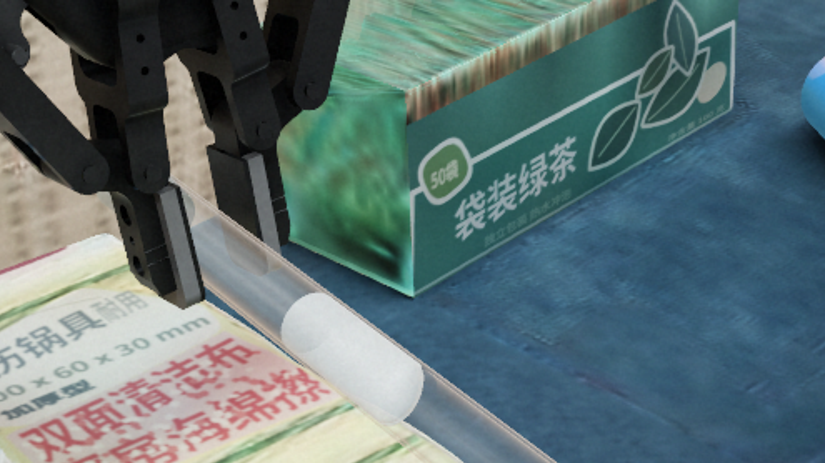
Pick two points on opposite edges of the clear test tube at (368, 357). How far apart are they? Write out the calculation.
Actual span: about 2.0 cm
Edge pixels: (340, 396), (386, 334)
Apparent span = sqrt((386 - 340)^2 + (396 - 334)^2) = 77 px
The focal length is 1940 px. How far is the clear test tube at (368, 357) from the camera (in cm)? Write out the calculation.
Distance from the camera = focal length * actual span / apparent span = 1940 * 2.0 / 77 = 50.4 cm
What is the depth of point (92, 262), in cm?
70.5
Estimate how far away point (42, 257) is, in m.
0.711
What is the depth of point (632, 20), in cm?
87.6
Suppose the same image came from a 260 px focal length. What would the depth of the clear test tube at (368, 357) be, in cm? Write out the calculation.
Distance from the camera = focal length * actual span / apparent span = 260 * 2.0 / 77 = 6.8 cm
